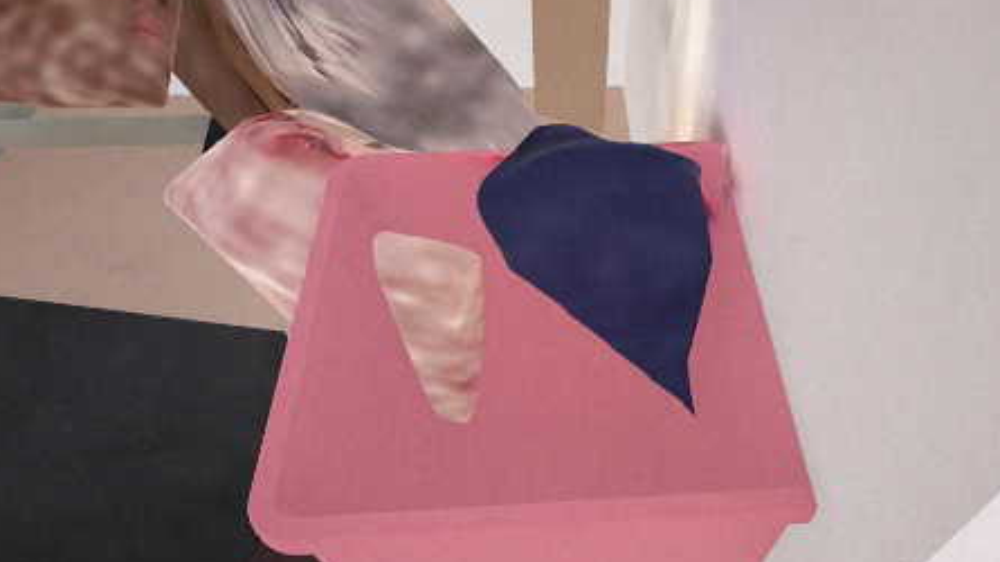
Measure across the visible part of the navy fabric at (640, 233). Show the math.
Physical span ≈ 15.0 cm
Edges: (573, 318), (696, 164)
Span in the image = √((696 - 573)² + (318 - 164)²) = 197 px
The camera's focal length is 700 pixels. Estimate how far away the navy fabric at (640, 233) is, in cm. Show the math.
Distance from the camera = focal length · physical span / span in the image = 700 · 15.0 / 197 = 53.3 cm
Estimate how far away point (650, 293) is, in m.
0.514
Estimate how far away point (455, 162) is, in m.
0.571
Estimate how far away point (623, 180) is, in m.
0.506
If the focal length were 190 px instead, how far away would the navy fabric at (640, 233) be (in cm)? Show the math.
Distance from the camera = focal length · physical span / span in the image = 190 · 15.0 / 197 = 14.5 cm
